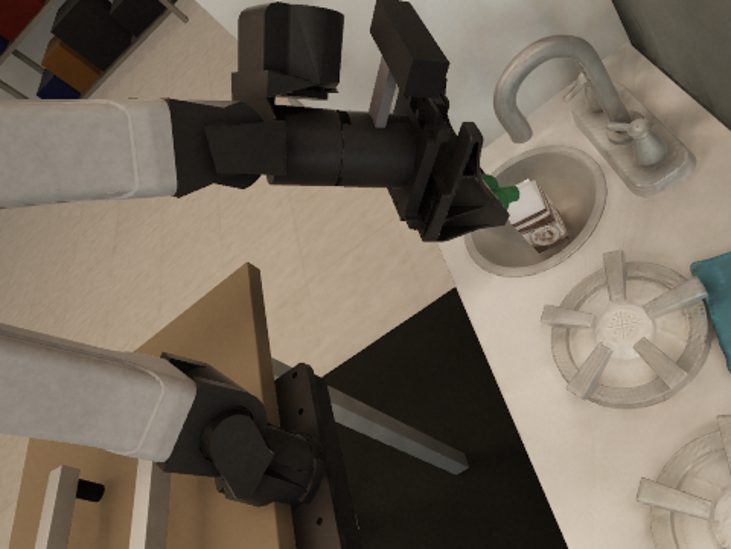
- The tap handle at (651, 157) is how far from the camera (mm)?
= 528
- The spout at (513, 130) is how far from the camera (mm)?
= 536
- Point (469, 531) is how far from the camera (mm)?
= 1018
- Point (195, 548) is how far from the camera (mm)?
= 502
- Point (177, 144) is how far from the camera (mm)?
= 357
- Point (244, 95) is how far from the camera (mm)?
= 416
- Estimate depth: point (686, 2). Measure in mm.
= 436
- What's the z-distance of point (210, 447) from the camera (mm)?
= 405
